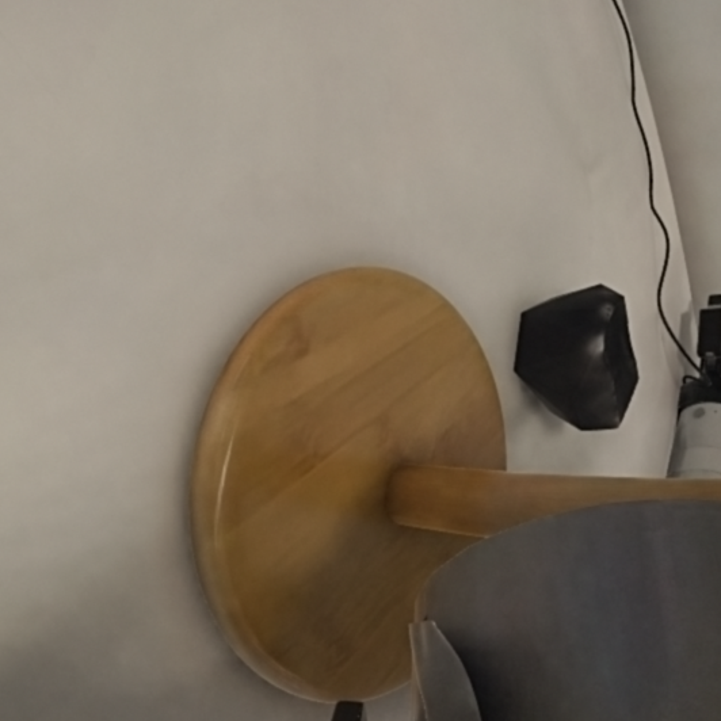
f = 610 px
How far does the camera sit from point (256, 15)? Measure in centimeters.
It's about 18.8 cm away.
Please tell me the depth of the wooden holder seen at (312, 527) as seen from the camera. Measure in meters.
The depth is 0.186 m.
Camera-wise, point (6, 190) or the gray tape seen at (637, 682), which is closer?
the gray tape seen at (637, 682)
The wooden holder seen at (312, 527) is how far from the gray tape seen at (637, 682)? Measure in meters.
That's roughly 0.118 m.
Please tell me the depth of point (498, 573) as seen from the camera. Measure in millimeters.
The camera is 114 mm from point (498, 573).
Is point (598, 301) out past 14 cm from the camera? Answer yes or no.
Yes.
